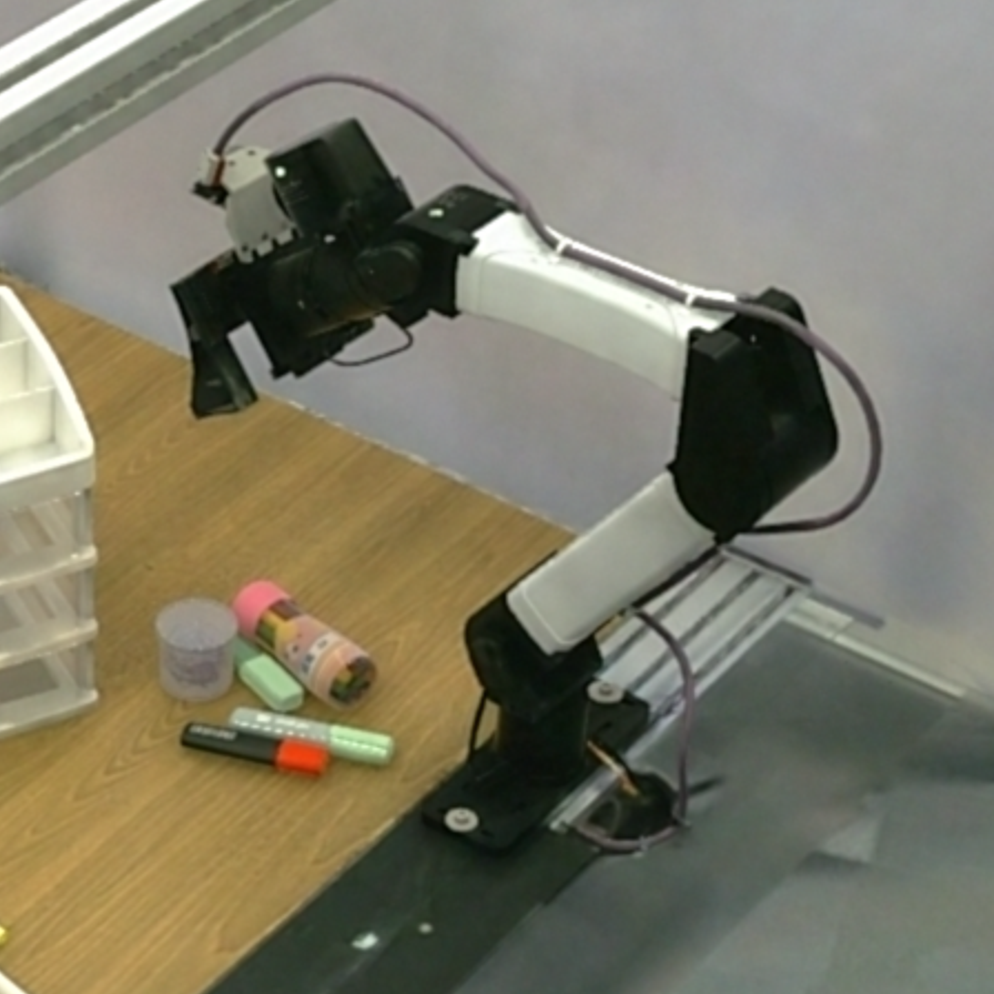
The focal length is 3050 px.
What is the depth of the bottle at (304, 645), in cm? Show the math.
Real span ~ 10.3 cm
Endpoints: (261, 614), (370, 695)
Span in pixels = sqrt((370 - 261)**2 + (695 - 614)**2) = 136 px
Distance from the camera = focal length * real span / span in pixels = 3050 * 10.3 / 136 = 231.0 cm
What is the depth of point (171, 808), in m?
2.142
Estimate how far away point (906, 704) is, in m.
2.213
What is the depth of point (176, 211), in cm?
257.9
